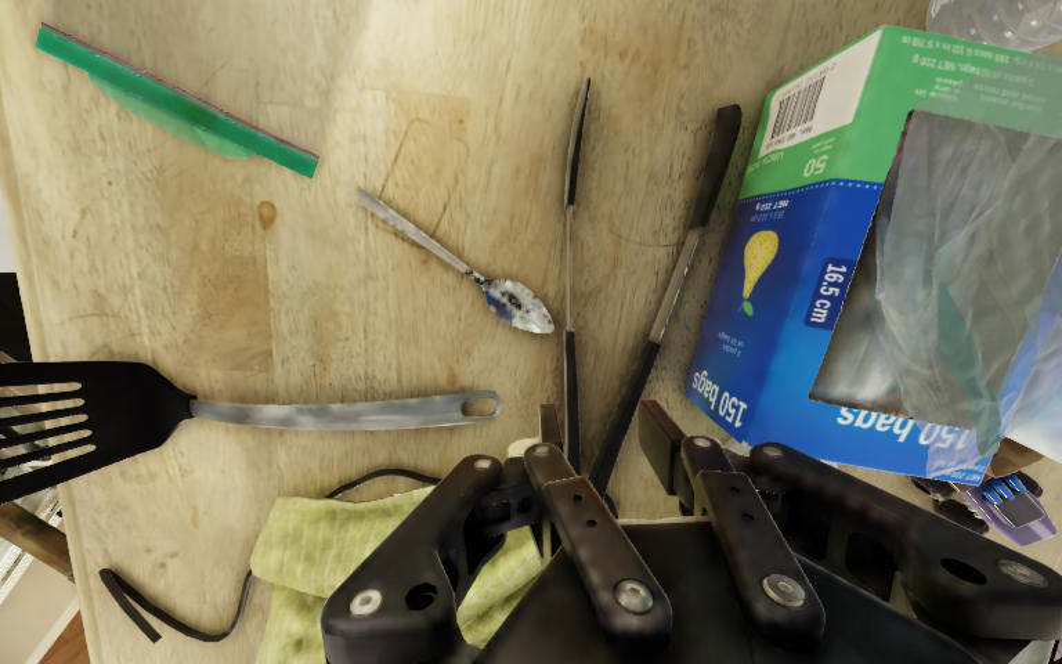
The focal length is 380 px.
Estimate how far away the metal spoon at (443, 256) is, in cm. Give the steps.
True size ≈ 15.1 cm
Edge pixels: (355, 197), (554, 330)
Apparent size = √((554 - 355)² + (330 - 197)²) = 239 px
Distance from the camera = focal length · true size / apparent size = 380 · 15.1 / 239 = 24.0 cm
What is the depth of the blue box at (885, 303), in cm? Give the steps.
True size ≈ 19.6 cm
Edge pixels: (859, 467), (930, 33)
Apparent size = √((930 - 859)² + (467 - 33)²) = 440 px
Distance from the camera = focal length · true size / apparent size = 380 · 19.6 / 440 = 16.9 cm
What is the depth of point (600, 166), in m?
0.238
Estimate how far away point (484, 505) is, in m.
0.108
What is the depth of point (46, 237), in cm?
24.2
